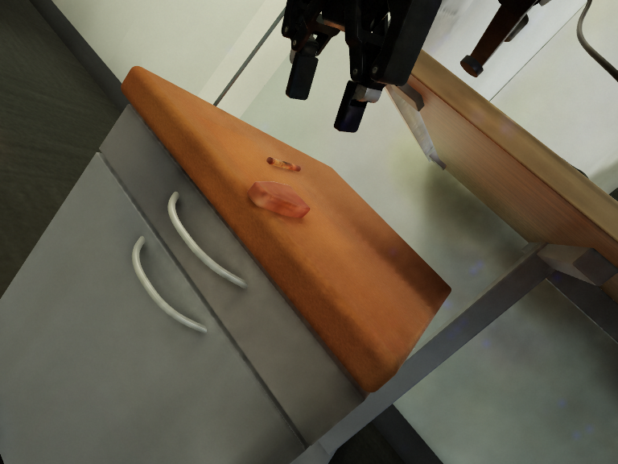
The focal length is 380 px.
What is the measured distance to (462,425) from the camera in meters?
1.108

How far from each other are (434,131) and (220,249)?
49.1 centimetres

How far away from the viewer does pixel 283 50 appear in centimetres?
135.5

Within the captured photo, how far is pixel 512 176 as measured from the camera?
0.488 m

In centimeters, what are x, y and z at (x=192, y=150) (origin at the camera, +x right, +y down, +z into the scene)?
(-11.1, -7.8, 36.1)

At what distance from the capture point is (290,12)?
1.062 feet

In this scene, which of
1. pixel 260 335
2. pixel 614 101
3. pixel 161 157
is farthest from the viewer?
pixel 614 101

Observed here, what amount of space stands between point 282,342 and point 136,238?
0.655ft

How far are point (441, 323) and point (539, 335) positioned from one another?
254 millimetres

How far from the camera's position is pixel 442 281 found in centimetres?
76.8

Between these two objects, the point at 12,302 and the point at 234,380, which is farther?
the point at 12,302

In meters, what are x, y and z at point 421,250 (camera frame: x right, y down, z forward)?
(0.344, 0.058, 1.159)

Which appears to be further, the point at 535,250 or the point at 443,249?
the point at 443,249

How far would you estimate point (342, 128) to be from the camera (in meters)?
0.295

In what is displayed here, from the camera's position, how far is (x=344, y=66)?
1.265m

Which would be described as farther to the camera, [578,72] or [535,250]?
[578,72]

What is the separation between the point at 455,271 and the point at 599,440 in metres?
0.546

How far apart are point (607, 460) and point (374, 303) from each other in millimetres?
1072

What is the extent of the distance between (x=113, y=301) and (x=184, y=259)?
112mm

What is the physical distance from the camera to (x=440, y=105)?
18.34 inches

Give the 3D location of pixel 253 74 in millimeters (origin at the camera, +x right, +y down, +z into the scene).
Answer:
(-204, -583, 1404)

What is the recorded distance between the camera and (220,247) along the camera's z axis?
1.173 ft

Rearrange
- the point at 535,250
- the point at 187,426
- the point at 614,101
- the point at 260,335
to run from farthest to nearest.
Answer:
the point at 614,101 > the point at 535,250 > the point at 187,426 > the point at 260,335
